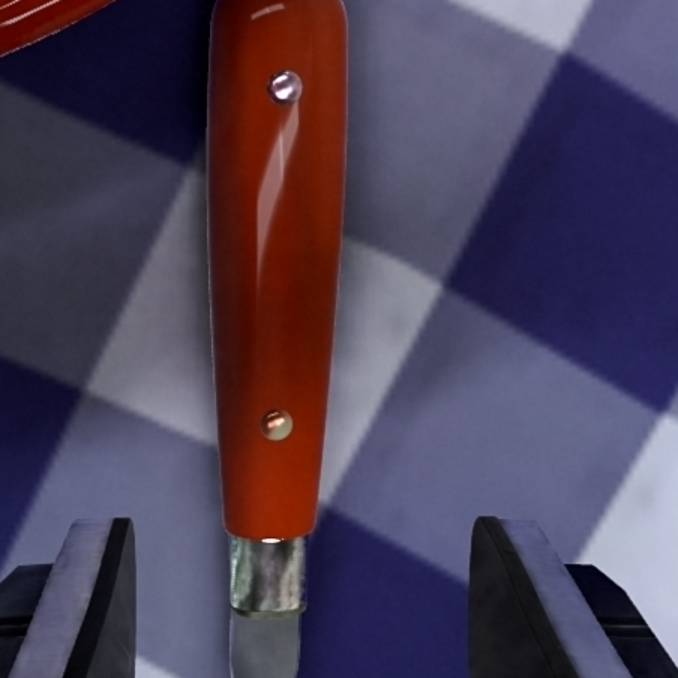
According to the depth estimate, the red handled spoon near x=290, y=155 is 6.0 inches from the camera.
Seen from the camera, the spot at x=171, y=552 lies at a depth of 7.1 inches.
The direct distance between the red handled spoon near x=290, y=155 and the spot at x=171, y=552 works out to 2.8 inches.
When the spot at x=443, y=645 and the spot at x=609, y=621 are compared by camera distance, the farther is the spot at x=443, y=645.
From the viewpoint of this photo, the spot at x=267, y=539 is 6.7 inches away.
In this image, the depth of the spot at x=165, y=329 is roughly 6.7 inches.
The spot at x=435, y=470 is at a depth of 7.1 inches.
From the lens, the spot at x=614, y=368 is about 7.0 inches away.
